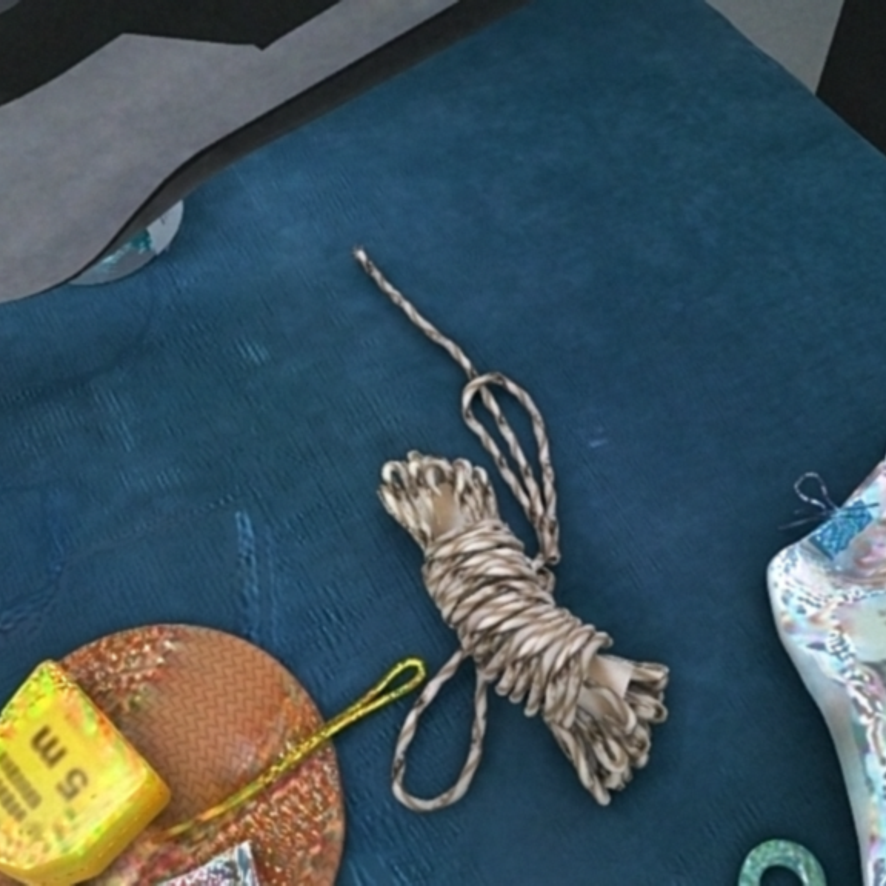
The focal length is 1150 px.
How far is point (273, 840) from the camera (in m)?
0.454
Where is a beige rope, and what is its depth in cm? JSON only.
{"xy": [525, 463], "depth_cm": 53.2}
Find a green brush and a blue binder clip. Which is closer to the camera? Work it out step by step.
Green brush: at (766, 854), depth ≈ 42.8 cm
Blue binder clip: at (839, 531), depth ≈ 47.6 cm
Depths: 42.8 < 47.6
Answer: green brush
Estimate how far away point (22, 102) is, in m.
0.188
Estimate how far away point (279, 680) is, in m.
0.490
